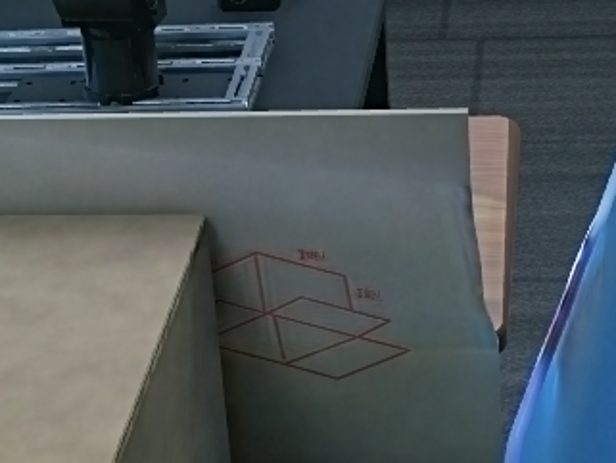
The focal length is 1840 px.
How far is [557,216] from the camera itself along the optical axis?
2.923m

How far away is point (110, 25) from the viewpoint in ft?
5.041

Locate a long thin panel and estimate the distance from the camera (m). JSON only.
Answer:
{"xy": [331, 385], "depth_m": 1.119}

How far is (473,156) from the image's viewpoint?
1330 millimetres

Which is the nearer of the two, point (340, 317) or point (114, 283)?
point (114, 283)

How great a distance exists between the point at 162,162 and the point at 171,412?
156mm

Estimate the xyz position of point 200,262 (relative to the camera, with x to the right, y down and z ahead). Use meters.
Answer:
(-0.061, 0.017, 1.037)

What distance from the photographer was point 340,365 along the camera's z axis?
1.110 metres

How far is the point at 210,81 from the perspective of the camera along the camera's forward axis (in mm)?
1589

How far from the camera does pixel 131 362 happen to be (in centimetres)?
91.1

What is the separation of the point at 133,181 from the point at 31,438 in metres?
0.232

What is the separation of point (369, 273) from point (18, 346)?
230 mm

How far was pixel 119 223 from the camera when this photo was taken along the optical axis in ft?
3.448

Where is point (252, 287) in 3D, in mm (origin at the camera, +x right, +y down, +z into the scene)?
(-33, 33, 1083)

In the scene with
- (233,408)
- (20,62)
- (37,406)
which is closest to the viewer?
(37,406)

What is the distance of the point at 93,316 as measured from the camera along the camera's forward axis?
956 mm

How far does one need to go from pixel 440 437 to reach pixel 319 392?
8.0 centimetres

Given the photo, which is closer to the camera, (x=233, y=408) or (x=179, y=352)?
(x=179, y=352)
